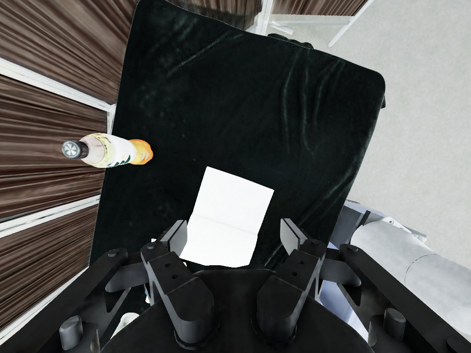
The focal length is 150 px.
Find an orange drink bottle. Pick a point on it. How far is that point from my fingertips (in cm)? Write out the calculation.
Where the fingertips would meet: pixel (233, 227), depth ≈ 14.6 cm
Orange drink bottle: pixel (119, 149), depth ≈ 30.6 cm
Ahead = object depth − fingertip depth = 30.6 − 14.6 = 16.0 cm
Right of the fingertips ≈ -22.9 cm
Down from the fingertips ≈ -10.1 cm
Total distance = √(ahead² + right² + down²) = √(16.0² + (-22.9)² + (-10.1)²) = 29.7 cm
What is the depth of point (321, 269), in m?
0.091
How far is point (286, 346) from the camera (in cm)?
4.5
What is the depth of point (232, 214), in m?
0.469
